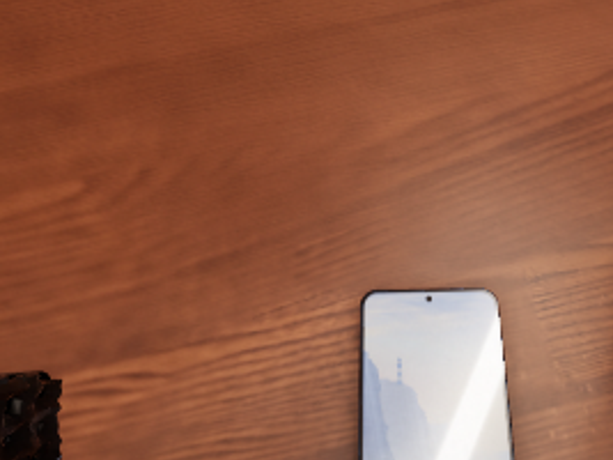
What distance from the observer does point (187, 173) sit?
1.152ft

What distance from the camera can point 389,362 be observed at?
0.901ft

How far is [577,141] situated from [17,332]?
0.350 metres

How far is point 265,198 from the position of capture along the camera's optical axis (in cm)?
33.6

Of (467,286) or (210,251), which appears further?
(210,251)

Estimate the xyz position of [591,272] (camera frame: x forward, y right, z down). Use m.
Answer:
(0.287, 0.164, 0.025)

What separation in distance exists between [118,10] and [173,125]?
120 millimetres

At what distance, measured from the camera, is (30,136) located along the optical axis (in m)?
0.379

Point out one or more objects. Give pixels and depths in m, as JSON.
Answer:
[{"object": "phone", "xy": [437, 408], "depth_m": 0.261}]

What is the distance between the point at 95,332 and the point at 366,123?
20.3cm

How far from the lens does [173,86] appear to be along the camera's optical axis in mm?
383

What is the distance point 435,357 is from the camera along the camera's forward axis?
0.272 m

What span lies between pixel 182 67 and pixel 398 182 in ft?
0.580

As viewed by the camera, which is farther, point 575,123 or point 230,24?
point 230,24

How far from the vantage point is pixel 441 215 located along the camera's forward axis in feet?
1.033

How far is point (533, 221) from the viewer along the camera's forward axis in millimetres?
305

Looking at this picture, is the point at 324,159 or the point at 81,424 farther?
the point at 324,159

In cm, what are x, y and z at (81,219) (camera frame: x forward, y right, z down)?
(34.6, -13.3, -0.6)
